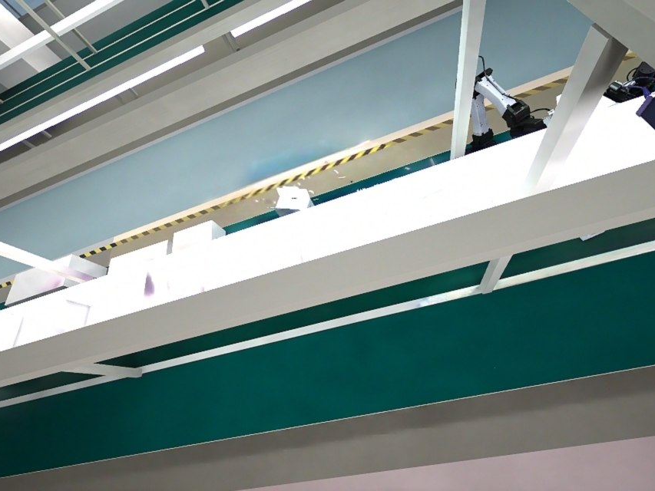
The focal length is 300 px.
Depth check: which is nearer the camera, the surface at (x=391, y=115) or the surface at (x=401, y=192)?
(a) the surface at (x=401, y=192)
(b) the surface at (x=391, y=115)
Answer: a
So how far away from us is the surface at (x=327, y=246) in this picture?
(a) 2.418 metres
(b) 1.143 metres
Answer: b
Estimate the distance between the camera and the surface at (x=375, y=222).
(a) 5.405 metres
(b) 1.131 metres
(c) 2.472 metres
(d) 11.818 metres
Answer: b
